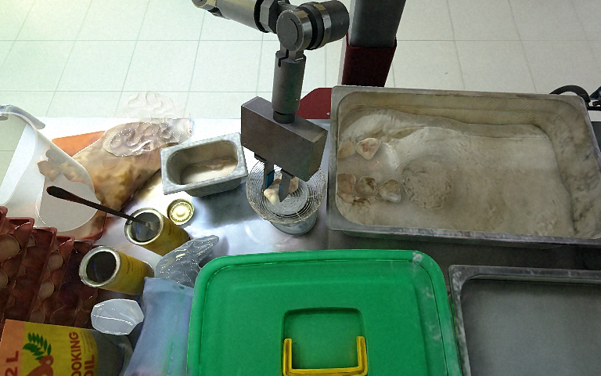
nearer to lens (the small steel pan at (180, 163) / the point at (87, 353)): The point at (87, 353)
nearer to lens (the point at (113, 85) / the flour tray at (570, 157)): The flour tray at (570, 157)
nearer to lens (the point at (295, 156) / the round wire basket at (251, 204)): The point at (295, 156)
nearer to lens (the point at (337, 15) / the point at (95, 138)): The point at (337, 15)
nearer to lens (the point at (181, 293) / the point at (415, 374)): The point at (415, 374)
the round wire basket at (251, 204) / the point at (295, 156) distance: 0.185 m
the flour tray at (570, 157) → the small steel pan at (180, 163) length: 0.840 m
